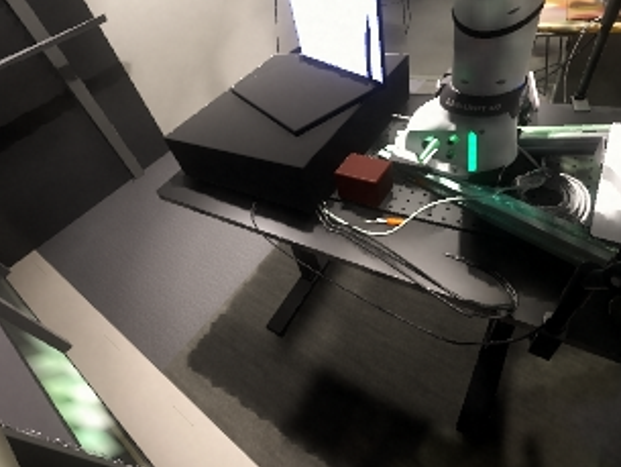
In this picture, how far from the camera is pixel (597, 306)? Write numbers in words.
Four hundred eighty-three millimetres.
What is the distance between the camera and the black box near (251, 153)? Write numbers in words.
Six hundred ninety-four millimetres.
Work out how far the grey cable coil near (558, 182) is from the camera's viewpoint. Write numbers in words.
Six hundred fourteen millimetres.
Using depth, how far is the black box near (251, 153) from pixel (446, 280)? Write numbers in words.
Four hundred thirty-seven millimetres.
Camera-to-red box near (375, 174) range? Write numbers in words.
Six hundred forty-nine millimetres.
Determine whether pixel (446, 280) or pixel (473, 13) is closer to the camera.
Pixel (473, 13).
